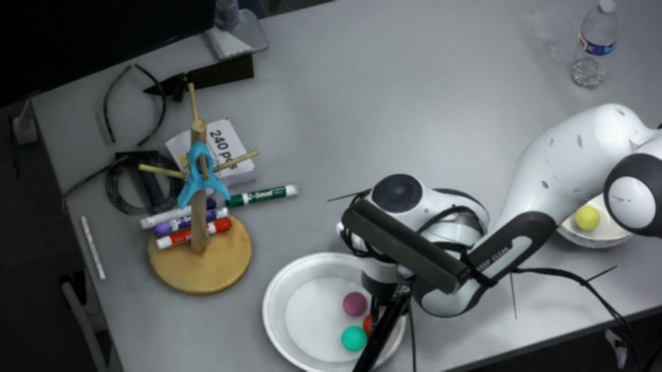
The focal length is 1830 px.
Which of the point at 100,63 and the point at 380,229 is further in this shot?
the point at 100,63

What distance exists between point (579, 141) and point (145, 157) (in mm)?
926

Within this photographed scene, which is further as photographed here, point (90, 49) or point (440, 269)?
point (90, 49)

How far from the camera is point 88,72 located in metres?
2.944

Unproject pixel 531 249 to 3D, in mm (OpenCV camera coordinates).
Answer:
(269, 85, 2455)

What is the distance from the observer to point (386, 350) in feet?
9.351

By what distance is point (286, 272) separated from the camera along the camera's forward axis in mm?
2917

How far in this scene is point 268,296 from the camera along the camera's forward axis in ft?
9.468

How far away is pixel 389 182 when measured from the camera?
2576 millimetres

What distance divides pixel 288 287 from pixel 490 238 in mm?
539

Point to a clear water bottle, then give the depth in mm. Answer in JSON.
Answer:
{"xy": [596, 27], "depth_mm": 3073}

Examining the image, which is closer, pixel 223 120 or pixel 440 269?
pixel 440 269

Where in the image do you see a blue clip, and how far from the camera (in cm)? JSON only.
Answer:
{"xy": [183, 198], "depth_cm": 274.3}

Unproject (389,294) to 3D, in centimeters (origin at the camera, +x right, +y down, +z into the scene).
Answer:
(8.6, 16.1, 271.9)

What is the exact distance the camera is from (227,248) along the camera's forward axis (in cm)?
295.3

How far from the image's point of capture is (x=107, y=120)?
307.9 centimetres

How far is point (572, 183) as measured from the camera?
94.10 inches

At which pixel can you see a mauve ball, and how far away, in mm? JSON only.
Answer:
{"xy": [353, 308], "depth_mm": 2876}

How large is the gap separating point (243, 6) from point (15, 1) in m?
1.005

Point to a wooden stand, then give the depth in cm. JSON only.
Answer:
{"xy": [209, 257], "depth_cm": 294.2}

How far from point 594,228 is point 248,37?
2.273 ft
